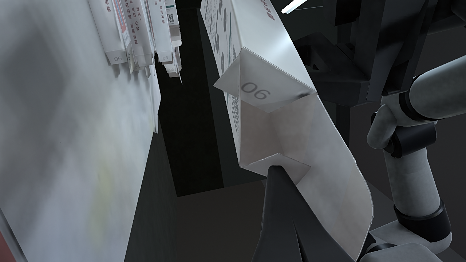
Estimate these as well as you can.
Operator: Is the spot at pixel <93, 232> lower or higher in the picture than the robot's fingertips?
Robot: Lower.
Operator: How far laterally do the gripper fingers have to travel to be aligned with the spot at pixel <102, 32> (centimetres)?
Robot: 18.6 centimetres left.
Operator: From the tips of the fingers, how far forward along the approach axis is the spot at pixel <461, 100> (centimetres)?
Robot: Around 15.7 centimetres.
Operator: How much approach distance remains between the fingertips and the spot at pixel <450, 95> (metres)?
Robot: Around 0.167 metres.
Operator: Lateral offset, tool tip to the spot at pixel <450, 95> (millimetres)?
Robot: 205 millimetres right.
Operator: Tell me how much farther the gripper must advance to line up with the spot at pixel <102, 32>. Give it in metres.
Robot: Around 0.292 metres.
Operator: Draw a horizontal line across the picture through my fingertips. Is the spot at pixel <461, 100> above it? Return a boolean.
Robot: True.
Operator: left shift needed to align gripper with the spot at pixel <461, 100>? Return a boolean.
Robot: False
